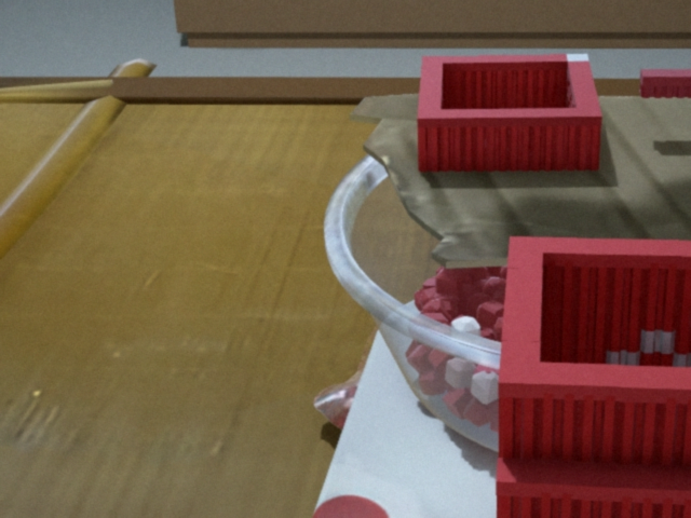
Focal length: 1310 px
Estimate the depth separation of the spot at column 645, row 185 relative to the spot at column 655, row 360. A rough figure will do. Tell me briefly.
11 cm behind.

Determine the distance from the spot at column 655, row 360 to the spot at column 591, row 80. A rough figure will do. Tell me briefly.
About 16 cm apart.

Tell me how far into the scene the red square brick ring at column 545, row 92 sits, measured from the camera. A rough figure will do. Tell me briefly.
44 cm from the camera.

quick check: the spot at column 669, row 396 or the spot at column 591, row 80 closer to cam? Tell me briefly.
The spot at column 669, row 396, I think.

